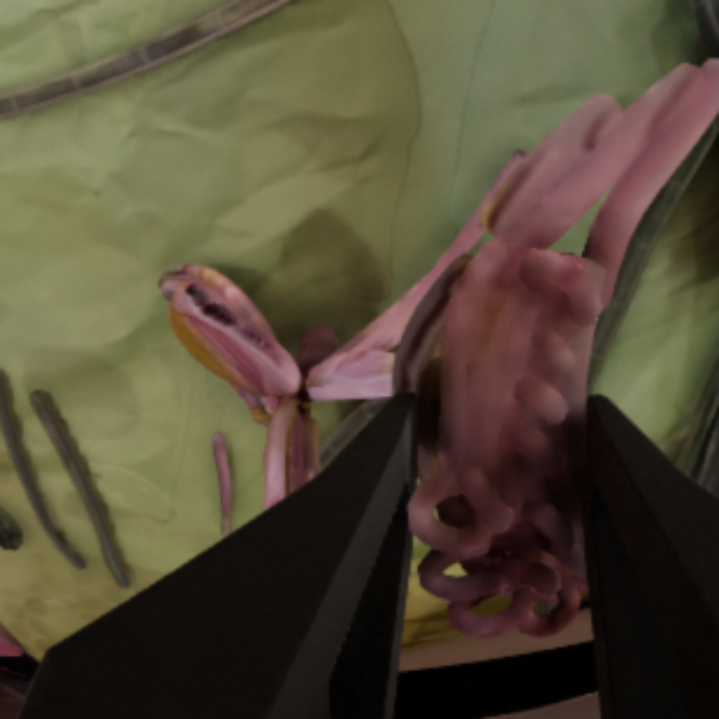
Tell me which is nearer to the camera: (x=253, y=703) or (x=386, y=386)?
(x=253, y=703)

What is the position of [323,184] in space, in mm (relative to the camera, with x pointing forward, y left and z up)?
(233, 12, 57)

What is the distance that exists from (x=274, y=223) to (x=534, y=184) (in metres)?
0.157

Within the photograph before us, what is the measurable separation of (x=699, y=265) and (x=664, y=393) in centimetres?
6.4

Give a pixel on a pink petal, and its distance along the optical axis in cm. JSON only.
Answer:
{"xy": [499, 453], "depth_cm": 10.5}

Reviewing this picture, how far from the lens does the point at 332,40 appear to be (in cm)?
20.1

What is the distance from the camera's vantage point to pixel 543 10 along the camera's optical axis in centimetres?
18.8

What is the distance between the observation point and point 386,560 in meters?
0.104

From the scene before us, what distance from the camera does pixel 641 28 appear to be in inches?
7.40

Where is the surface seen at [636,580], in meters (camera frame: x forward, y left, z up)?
(0.096, -0.038, -0.033)

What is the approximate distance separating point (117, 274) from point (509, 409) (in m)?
0.201

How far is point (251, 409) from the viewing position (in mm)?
289

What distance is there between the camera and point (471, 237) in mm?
224

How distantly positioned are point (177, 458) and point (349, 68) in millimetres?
198

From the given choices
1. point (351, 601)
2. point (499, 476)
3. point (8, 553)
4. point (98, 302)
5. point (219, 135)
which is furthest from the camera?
point (8, 553)

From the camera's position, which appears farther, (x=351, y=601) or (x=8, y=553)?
(x=8, y=553)

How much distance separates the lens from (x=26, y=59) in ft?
0.696

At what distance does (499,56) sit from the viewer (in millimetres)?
199
